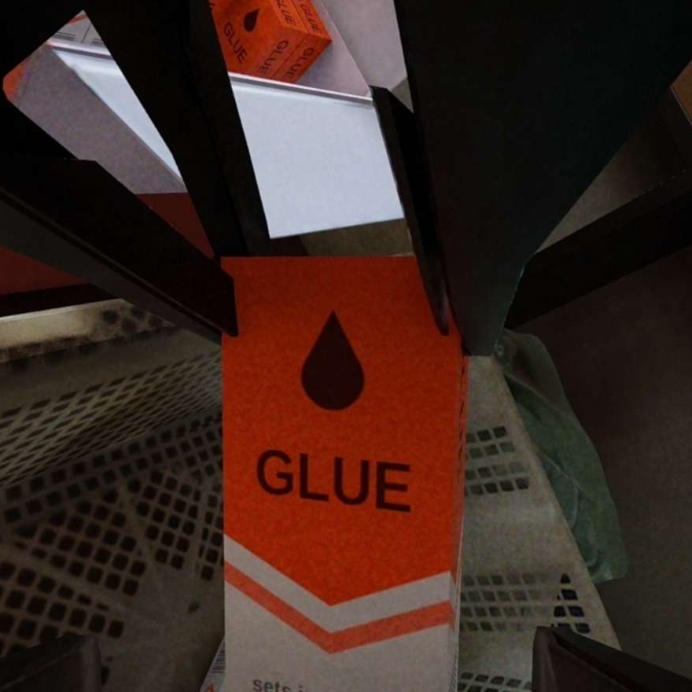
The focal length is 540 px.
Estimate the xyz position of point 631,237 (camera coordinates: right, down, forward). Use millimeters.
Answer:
(419, -160, 792)

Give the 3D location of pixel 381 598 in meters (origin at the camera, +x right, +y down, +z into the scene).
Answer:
(0.006, 0.039, 0.084)

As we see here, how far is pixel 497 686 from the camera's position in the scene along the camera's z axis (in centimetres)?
44.2

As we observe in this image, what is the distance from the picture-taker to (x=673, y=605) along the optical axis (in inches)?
35.85

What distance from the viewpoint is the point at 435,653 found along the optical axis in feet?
0.271

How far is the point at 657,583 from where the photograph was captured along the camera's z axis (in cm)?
92.9

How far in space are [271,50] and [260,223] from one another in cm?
27.6

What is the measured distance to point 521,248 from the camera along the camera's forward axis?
0.050m

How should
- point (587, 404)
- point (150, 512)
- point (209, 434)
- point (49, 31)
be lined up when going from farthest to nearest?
point (587, 404) → point (209, 434) → point (150, 512) → point (49, 31)

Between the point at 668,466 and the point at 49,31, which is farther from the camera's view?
the point at 668,466

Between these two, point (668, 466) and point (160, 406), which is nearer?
point (160, 406)

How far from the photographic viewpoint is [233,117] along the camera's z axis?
8.8 centimetres

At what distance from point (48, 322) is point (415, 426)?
0.170 meters

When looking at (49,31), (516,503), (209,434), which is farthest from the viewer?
(516,503)

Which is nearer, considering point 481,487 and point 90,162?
point 90,162

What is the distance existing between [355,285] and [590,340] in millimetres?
1041

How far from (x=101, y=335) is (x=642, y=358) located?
0.965 meters

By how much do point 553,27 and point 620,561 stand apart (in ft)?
2.719

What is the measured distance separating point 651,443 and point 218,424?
2.696 ft

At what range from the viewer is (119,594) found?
0.328 m

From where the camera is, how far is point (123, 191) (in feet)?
0.209

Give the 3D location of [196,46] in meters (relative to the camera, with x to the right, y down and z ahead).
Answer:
(-0.022, -0.044, 0.079)

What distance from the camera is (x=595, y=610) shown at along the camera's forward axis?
0.424 metres
